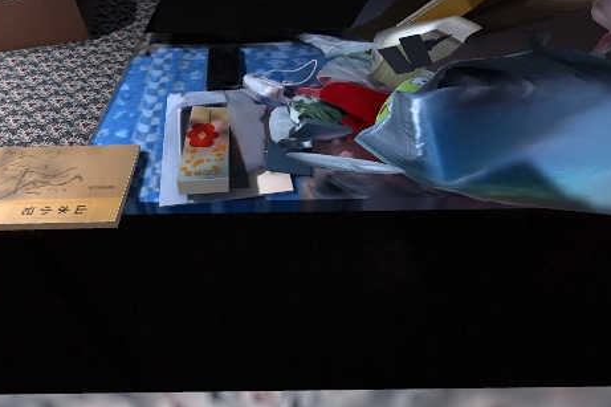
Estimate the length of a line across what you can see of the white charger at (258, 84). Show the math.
Real size: about 8.1 cm
Endpoints: (244, 79), (283, 93)
Apparent size = sqrt((283 - 244)^2 + (93 - 79)^2) = 41 px
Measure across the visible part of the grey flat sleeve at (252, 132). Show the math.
Real size: about 5.7 cm
Endpoints: (232, 134), (264, 131)
Apparent size = sqrt((264 - 232)^2 + (134 - 131)^2) = 32 px
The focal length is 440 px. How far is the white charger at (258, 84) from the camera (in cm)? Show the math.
Distance from the camera = focal length * real size / apparent size = 440 * 8.1 / 41 = 86.9 cm
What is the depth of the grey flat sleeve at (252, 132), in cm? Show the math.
Distance from the camera = focal length * real size / apparent size = 440 * 5.7 / 32 = 78.4 cm
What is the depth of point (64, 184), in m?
0.676
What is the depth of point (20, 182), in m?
0.682
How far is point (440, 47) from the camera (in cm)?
70.5
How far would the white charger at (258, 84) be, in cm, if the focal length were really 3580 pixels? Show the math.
Distance from the camera = focal length * real size / apparent size = 3580 * 8.1 / 41 = 707.3 cm
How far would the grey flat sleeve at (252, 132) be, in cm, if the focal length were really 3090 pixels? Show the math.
Distance from the camera = focal length * real size / apparent size = 3090 * 5.7 / 32 = 550.4 cm
